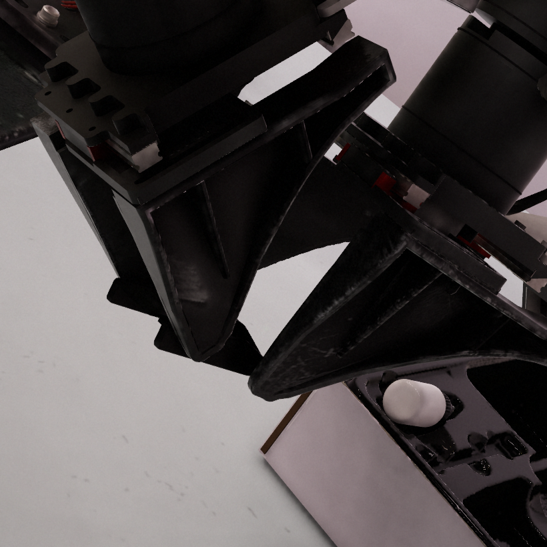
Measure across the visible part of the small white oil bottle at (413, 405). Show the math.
Actual span ≈ 2.0 cm
Endpoints: (410, 424), (418, 381)
Apparent span = sqrt((418 - 410)^2 + (424 - 381)^2) = 44 px
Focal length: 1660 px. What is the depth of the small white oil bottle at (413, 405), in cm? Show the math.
Distance from the camera = focal length * actual span / apparent span = 1660 * 2.0 / 44 = 75.5 cm
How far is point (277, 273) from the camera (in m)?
0.905
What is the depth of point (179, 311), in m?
0.559
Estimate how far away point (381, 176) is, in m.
0.582
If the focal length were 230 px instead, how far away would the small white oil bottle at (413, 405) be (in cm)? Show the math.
Distance from the camera = focal length * actual span / apparent span = 230 * 2.0 / 44 = 10.5 cm
